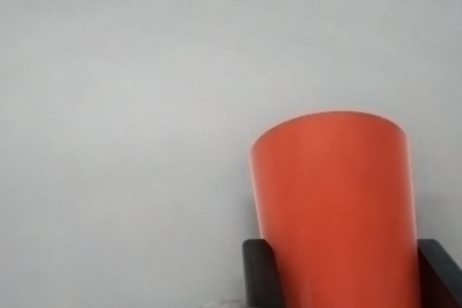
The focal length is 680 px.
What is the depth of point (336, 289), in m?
0.143
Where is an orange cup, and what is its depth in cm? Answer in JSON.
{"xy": [339, 260], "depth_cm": 14.5}
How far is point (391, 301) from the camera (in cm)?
14.2
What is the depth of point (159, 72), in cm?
23.5
